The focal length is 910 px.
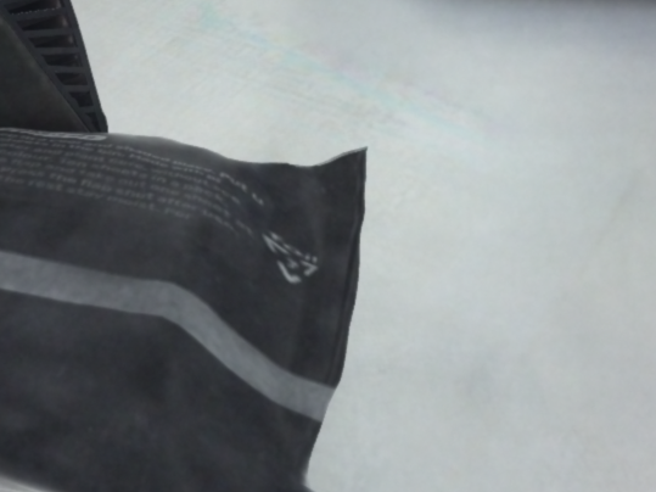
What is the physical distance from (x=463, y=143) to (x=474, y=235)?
0.121 ft

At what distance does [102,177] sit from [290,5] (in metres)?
0.183

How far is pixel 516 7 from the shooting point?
0.318 m

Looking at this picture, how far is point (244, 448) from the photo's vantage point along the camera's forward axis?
13.4 cm

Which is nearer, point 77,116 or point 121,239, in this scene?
point 121,239

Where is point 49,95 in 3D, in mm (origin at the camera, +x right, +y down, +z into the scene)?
(-53, -29, 173)

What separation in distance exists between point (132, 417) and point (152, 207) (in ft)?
0.132

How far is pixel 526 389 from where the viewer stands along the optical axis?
220 millimetres

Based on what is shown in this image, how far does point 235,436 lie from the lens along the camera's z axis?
0.135 metres

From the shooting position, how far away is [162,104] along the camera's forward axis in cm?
29.0

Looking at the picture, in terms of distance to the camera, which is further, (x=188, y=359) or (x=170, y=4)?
(x=170, y=4)

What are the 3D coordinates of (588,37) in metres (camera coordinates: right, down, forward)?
(0.089, -0.071, 0.307)

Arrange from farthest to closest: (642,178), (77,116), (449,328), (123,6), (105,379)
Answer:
1. (123,6)
2. (642,178)
3. (449,328)
4. (77,116)
5. (105,379)

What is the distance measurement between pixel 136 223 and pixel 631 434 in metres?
0.130

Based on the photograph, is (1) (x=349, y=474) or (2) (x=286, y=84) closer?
(1) (x=349, y=474)

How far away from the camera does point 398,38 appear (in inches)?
12.16

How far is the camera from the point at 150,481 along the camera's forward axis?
122mm

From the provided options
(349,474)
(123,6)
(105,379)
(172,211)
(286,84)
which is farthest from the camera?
(123,6)

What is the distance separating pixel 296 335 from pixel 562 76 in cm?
17.7

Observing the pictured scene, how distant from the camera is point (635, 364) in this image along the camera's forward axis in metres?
0.224

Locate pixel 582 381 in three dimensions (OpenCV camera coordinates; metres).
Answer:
(0.062, 0.033, 0.221)

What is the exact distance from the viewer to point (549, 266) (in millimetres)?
244

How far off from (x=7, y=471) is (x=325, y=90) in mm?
192
